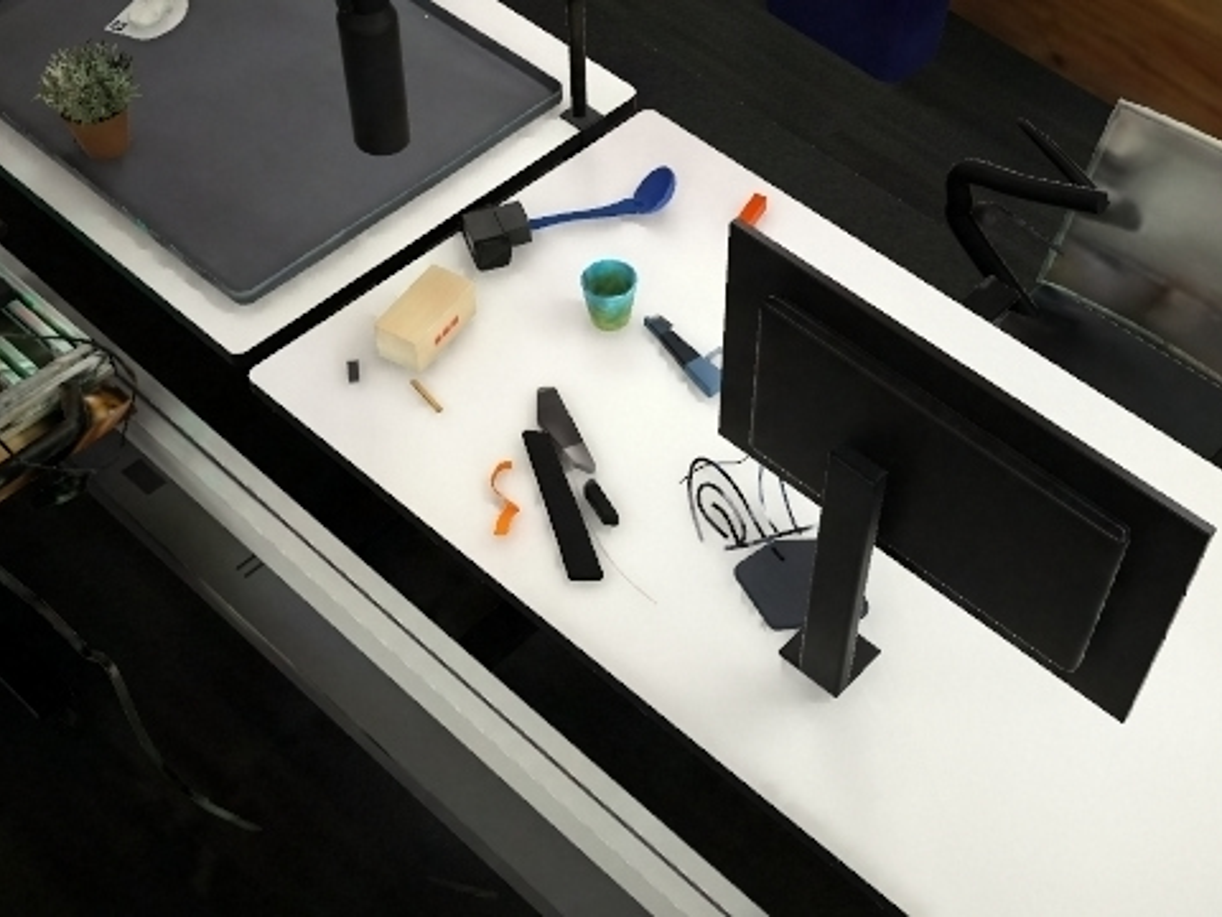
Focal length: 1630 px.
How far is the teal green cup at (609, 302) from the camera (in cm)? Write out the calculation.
True size ≈ 9.5 cm
Edges: (609, 259), (609, 330)
Size in the image = 330 − 259 = 71 px
Depth = focal length × true size ÷ size in the image = 1630 × 9.5 ÷ 71 = 218.1 cm
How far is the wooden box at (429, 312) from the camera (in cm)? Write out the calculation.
True size ≈ 14.5 cm
Edges: (388, 358), (462, 277)
Size in the image = √((462 − 388)² + (358 − 277)²) = 110 px
Depth = focal length × true size ÷ size in the image = 1630 × 14.5 ÷ 110 = 214.9 cm
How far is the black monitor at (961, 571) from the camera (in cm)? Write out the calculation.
True size ≈ 53.9 cm
Edges: (718, 413), (1142, 688)
Size in the image = √((1142 − 718)² + (688 − 413)²) = 505 px
Depth = focal length × true size ÷ size in the image = 1630 × 53.9 ÷ 505 = 174.0 cm
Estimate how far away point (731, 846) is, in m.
2.57
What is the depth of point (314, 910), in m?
2.46
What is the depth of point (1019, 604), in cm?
157.1
